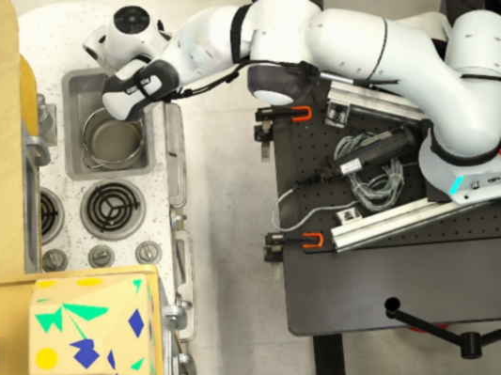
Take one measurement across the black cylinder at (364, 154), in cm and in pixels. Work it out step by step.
True size ≈ 24.9 cm
Edges: (289, 184), (412, 136)
Size in the image = √((412 − 289)² + (184 − 136)²) = 132 px
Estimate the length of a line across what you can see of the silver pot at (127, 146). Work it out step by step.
True size ≈ 13.4 cm
Edges: (82, 138), (143, 138)
Size in the image = 143 − 82 = 61 px
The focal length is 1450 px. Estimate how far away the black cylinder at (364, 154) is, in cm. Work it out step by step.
Distance from the camera = focal length × true size ÷ size in the image = 1450 × 24.9 ÷ 132 = 273.5 cm
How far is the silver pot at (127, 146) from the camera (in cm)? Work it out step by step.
Distance from the camera = focal length × true size ÷ size in the image = 1450 × 13.4 ÷ 61 = 318.5 cm
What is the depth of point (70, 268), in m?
2.910
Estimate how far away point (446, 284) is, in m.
2.702
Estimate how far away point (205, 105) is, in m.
3.648
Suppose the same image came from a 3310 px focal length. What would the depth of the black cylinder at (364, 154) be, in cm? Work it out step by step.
Distance from the camera = focal length × true size ÷ size in the image = 3310 × 24.9 ÷ 132 = 624.4 cm
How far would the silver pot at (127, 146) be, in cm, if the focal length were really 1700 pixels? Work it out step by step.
Distance from the camera = focal length × true size ÷ size in the image = 1700 × 13.4 ÷ 61 = 373.4 cm
